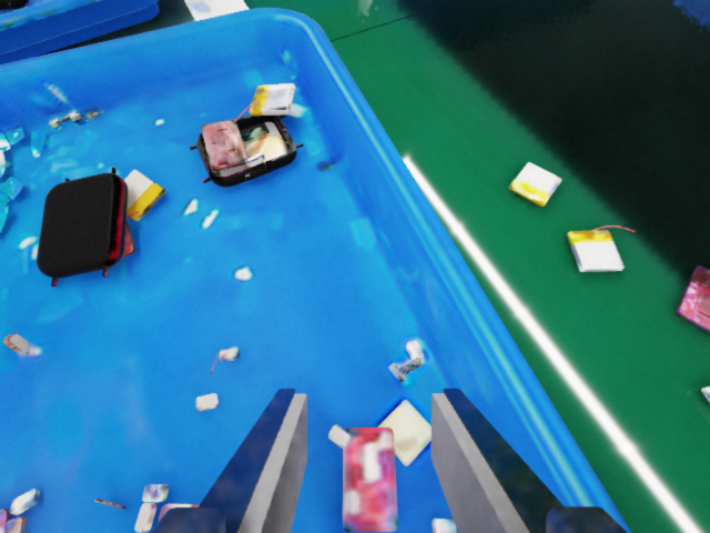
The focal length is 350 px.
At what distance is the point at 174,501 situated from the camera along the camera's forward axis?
0.362 ft

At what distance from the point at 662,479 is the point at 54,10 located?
36.2 cm

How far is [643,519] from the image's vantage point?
11.6 cm

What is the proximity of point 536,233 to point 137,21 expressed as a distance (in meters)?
0.295

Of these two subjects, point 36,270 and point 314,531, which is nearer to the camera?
point 314,531

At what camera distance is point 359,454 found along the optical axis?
113 mm

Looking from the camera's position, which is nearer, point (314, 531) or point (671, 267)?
point (314, 531)

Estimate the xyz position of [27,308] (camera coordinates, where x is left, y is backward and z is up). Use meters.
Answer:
(0.130, -0.139, -0.016)

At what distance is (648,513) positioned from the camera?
11.6 centimetres

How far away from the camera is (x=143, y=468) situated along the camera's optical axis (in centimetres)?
11.4

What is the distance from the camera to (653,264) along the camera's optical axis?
0.518 ft

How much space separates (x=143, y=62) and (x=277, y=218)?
0.119 metres

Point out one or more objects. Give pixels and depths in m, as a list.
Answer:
- open gadget case (237, 139): 0.169 m
- battery (588, 244): 0.157 m
- red board (374, 461): 0.112 m

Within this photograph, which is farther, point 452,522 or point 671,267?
point 671,267

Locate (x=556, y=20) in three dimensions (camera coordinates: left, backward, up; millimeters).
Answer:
(-140, -244, 171)

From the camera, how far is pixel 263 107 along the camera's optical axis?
16.9cm

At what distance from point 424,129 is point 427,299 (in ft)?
0.360

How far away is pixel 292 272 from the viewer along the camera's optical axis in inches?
5.73
